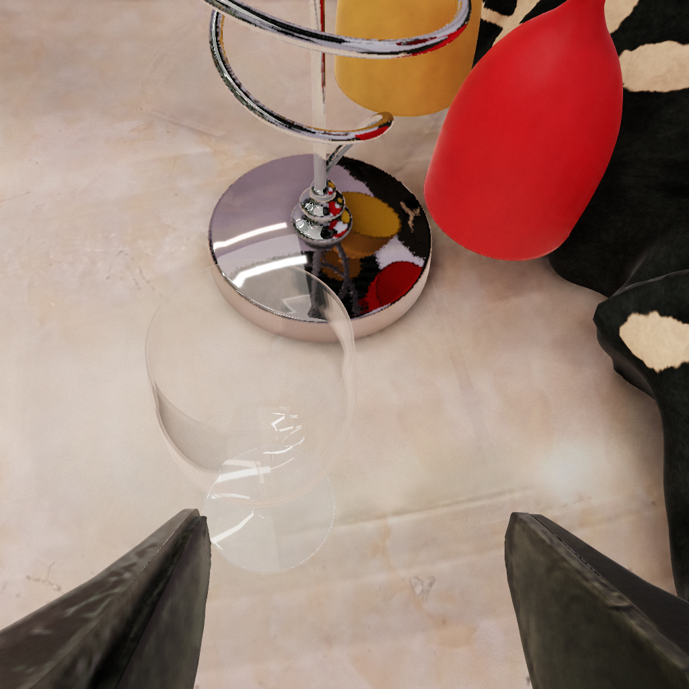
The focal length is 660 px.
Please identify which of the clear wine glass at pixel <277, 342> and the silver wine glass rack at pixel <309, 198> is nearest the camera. Going with the clear wine glass.
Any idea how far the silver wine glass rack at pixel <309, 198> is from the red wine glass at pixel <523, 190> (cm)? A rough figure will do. approx 14cm
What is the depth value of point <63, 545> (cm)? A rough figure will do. I'd estimate 32cm.
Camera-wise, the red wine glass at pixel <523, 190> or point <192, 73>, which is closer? The red wine glass at pixel <523, 190>, by the look of it.
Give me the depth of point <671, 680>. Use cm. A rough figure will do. I'd estimate 7cm.
